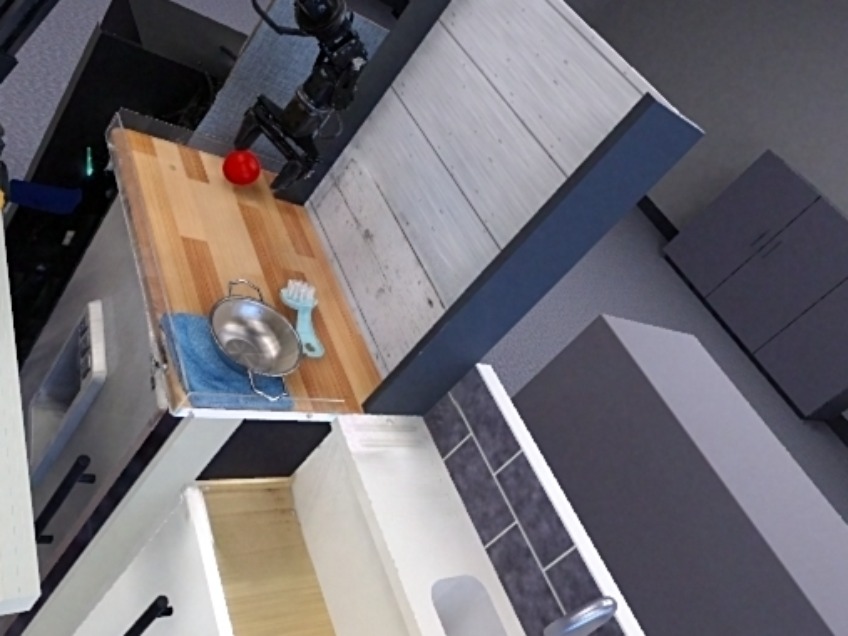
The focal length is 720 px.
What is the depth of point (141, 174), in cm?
79.2
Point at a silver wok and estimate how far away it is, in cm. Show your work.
Position in the image: (234, 337)
Edges: (219, 300), (285, 374)
Span in pixels = sqrt((285 - 219)^2 + (374 - 300)^2) = 99 px
Actual span: about 9.4 cm
Depth = focal length * actual span / span in pixels = 720 * 9.4 / 99 = 68.4 cm
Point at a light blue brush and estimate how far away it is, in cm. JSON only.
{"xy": [291, 293], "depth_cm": 78.0}
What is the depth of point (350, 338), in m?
0.811
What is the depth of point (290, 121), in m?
0.763
